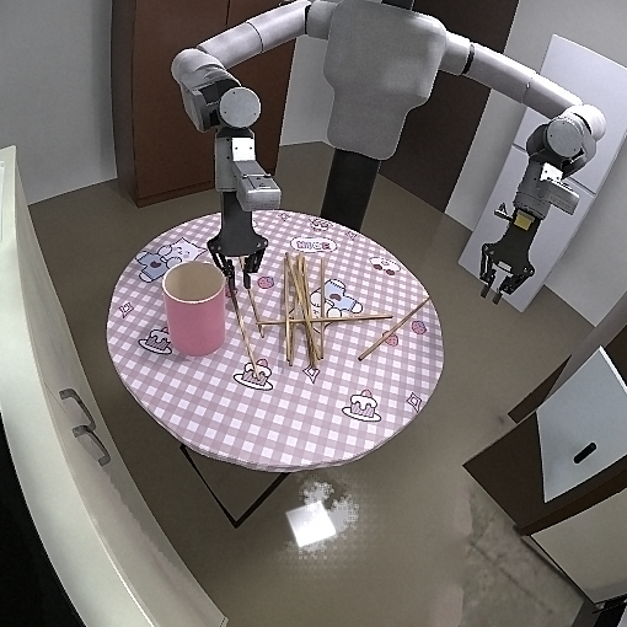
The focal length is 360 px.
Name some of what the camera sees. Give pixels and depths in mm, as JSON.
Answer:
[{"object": "pink cup", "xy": [198, 305], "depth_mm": 423}]

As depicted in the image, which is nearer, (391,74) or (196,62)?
(196,62)

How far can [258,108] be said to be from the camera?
42.8 cm

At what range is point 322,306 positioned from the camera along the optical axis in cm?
60.4

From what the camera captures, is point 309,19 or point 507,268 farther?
point 309,19

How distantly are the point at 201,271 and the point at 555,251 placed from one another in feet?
6.366

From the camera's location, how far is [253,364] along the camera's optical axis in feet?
1.637

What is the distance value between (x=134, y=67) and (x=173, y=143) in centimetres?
55.8

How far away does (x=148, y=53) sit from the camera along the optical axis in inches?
54.22

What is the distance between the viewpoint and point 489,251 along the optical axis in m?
0.484

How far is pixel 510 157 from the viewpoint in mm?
1650

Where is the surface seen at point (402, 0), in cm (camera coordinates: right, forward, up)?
(20.1, 55.1, 67.7)

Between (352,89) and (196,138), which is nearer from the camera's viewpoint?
(352,89)

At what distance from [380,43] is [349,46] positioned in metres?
0.068

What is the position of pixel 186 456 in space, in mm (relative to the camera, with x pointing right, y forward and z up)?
(-420, 1080, -482)

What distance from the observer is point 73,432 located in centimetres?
42.5

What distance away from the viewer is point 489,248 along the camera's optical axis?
48.3 cm
